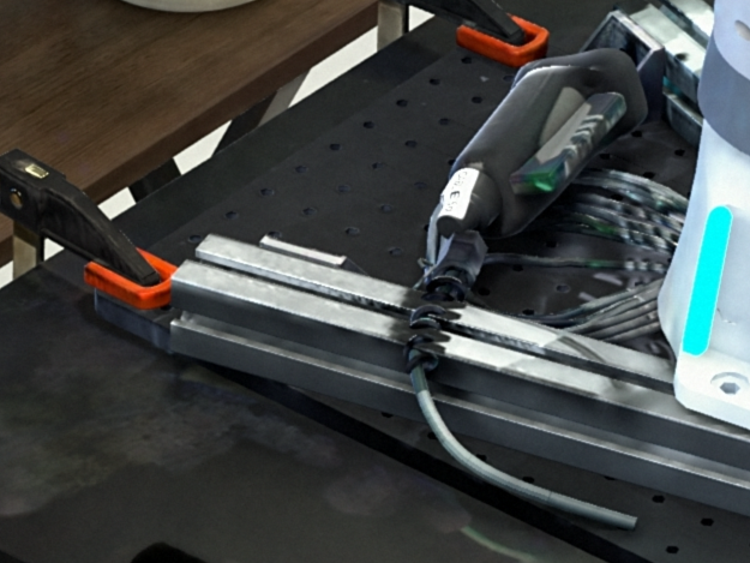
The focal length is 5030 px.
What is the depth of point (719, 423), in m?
2.092
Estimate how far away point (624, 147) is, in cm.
233.9
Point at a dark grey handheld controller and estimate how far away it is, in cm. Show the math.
Location: (589, 108)
Edge pixels: (499, 105), (569, 183)
Apparent span = √((569 - 499)² + (183 - 105)²) = 105 px
Physical span ≈ 4.7 cm
Depth = focal length × physical span / apparent span = 5030 × 4.7 / 105 = 225.2 cm
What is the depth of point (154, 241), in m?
2.283
